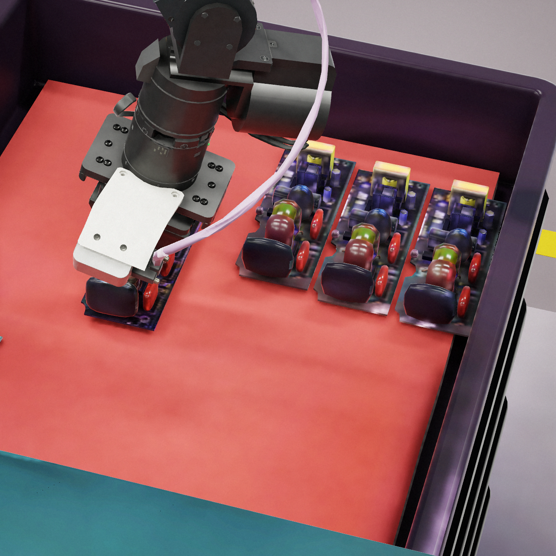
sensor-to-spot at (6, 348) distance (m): 1.43
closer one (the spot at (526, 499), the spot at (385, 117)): spot at (385, 117)
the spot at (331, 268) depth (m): 1.46
